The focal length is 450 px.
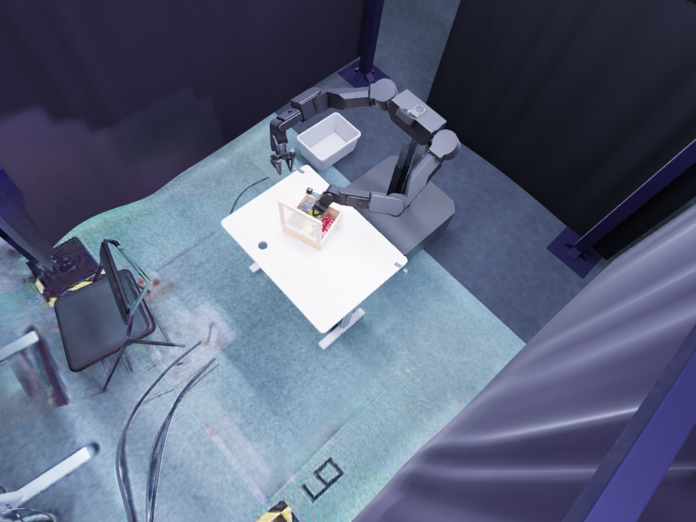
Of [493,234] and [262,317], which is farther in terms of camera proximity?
[493,234]

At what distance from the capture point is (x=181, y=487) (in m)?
2.30

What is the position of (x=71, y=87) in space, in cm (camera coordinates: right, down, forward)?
(-128.5, -80.8, 208.1)

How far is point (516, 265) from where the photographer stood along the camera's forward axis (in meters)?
3.10

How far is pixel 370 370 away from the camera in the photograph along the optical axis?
2668 millimetres

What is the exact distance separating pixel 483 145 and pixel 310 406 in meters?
2.28

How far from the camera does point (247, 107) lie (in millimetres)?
3067

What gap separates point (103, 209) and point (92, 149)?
1.606 ft

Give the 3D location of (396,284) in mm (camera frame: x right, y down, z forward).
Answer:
(319, 154, 2938)

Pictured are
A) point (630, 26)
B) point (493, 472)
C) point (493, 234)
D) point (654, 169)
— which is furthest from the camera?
point (493, 234)

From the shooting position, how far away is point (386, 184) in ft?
9.75

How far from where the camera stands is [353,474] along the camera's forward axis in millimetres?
2409

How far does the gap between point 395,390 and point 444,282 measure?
800mm

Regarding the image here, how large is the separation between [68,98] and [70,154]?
343mm

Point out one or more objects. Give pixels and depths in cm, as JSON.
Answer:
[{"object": "black folding chair", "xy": [110, 302], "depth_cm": 228.5}, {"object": "wooden tea box", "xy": [310, 229], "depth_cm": 212.2}, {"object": "crate", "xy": [321, 136], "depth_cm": 336.4}]

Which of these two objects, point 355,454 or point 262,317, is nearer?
point 355,454

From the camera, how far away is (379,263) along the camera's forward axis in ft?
7.52

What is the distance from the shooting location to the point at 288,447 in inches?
95.94
